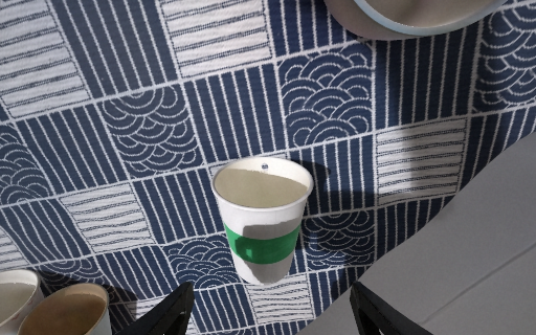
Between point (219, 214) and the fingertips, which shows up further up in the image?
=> In the image, point (219, 214) appears further up.
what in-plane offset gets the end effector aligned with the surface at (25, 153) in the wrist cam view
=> Move 22.4 cm left and 5.9 cm up.
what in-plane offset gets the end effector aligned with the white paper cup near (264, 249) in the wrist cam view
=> Move 0.5 cm left and 0.1 cm up.
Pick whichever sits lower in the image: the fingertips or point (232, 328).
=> In the image, point (232, 328) appears lower than the fingertips.
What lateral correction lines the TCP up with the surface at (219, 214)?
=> For the surface at (219, 214): 5.2 cm left.
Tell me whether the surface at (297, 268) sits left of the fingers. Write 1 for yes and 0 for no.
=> 0
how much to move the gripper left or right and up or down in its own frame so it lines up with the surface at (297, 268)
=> The gripper should go 3.2 cm right and 7.9 cm down.
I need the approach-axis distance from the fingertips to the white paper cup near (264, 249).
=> 3.5 cm or so.
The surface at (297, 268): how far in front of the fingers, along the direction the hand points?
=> Around 10.8 cm forward.
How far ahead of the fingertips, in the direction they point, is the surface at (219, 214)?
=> Roughly 10.1 cm ahead of the tips.
